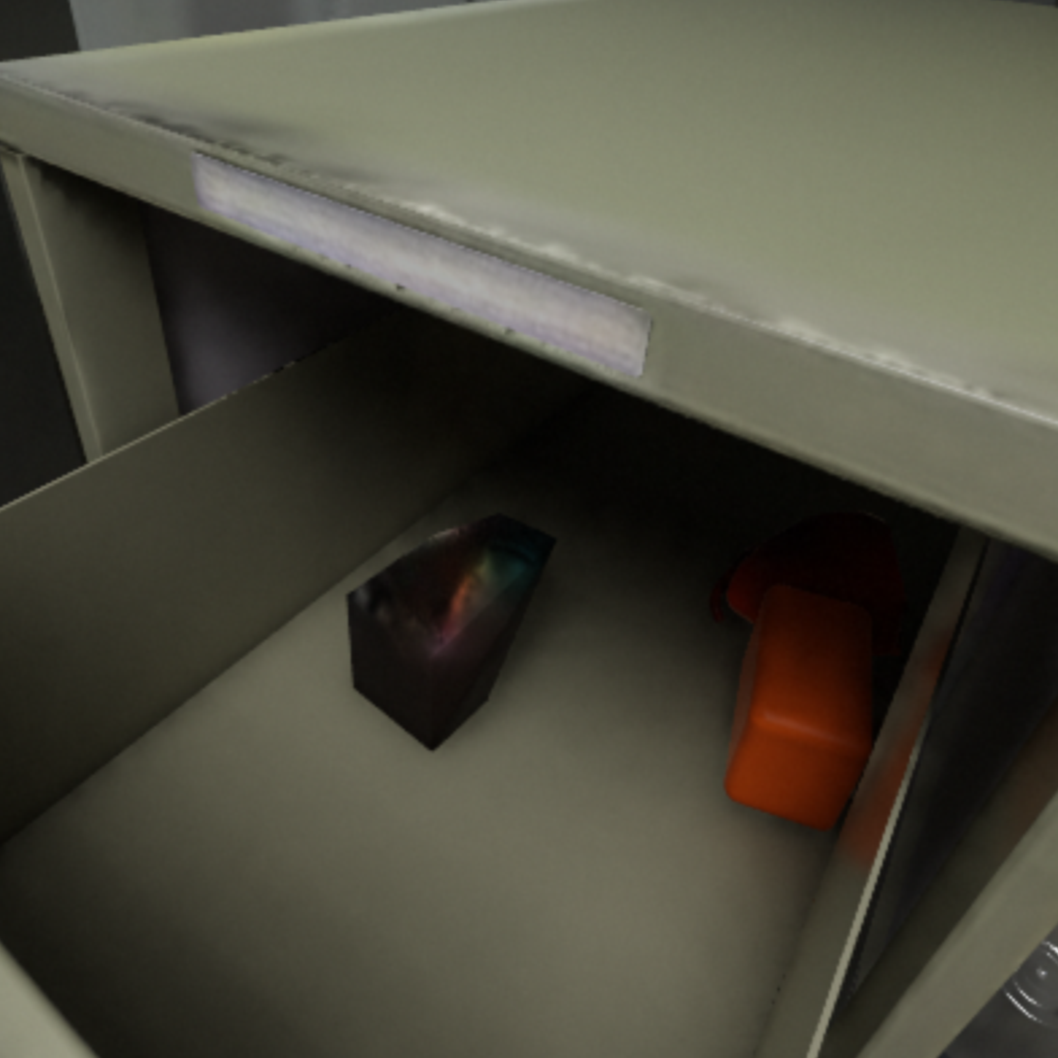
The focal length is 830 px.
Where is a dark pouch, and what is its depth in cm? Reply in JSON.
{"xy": [462, 627], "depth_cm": 38.8}
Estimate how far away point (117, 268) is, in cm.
34.2
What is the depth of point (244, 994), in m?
0.34
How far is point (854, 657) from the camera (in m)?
0.41
